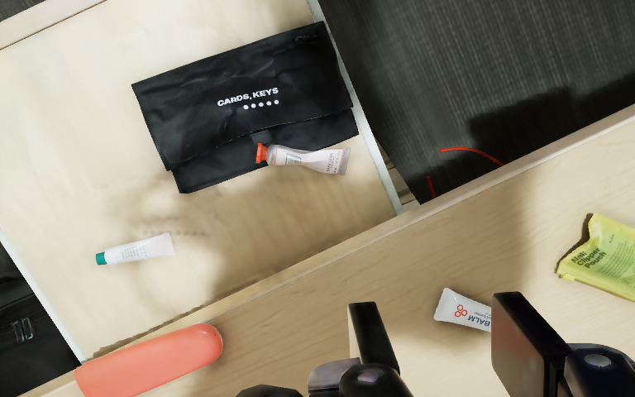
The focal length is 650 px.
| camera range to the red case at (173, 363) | 53.4 cm |
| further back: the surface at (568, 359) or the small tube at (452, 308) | the small tube at (452, 308) |
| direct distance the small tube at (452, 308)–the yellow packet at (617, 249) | 14.1 cm |
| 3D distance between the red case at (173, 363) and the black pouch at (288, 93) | 24.3 cm |
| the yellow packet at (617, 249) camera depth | 52.5 cm |
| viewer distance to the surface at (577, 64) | 127.1 cm |
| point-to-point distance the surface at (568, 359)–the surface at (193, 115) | 45.3 cm |
